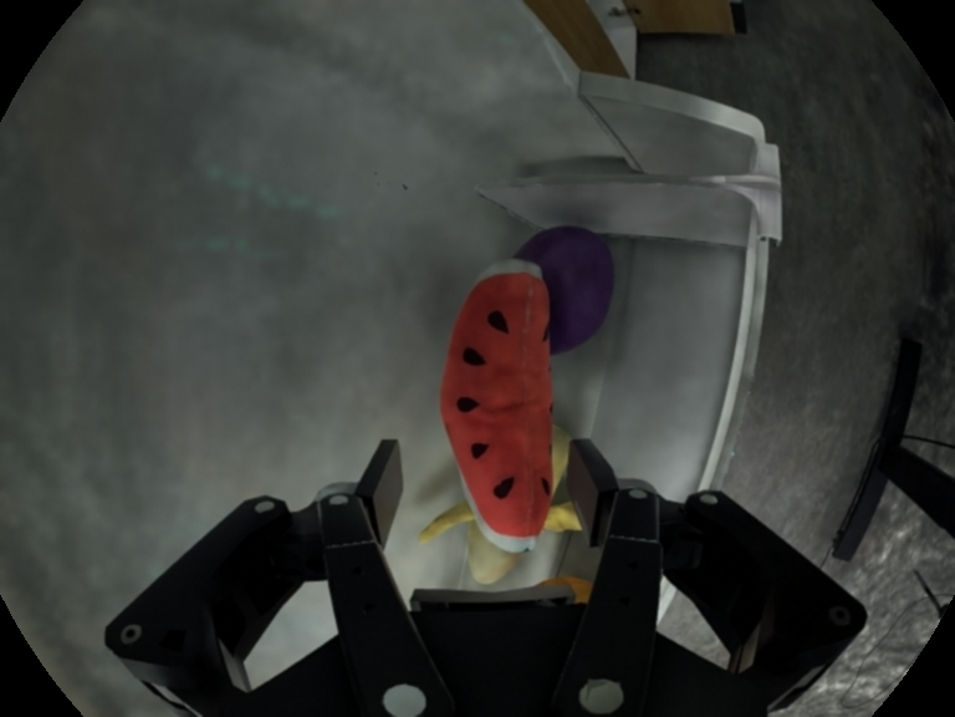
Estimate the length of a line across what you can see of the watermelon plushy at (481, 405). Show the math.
True size: about 5.5 cm
Edges: (440, 405), (551, 405)
Size in the image = 551 - 440 = 111 px
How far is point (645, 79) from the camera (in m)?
0.936
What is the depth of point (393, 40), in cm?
12.0
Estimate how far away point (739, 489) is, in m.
0.813
